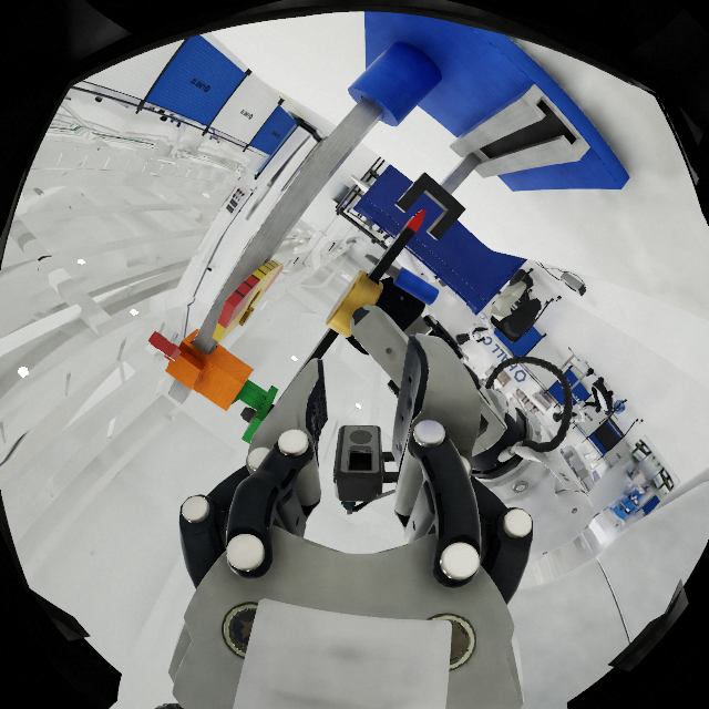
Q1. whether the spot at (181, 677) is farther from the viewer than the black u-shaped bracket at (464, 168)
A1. No.

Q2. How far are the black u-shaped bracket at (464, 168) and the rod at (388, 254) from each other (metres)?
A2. They're about 0.097 m apart.

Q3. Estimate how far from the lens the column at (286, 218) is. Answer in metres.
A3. Its depth is about 0.170 m.

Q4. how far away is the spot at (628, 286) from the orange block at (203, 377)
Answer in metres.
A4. I'd say 0.326 m.

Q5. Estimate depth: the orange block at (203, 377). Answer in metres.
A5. Roughly 0.209 m from the viewpoint.

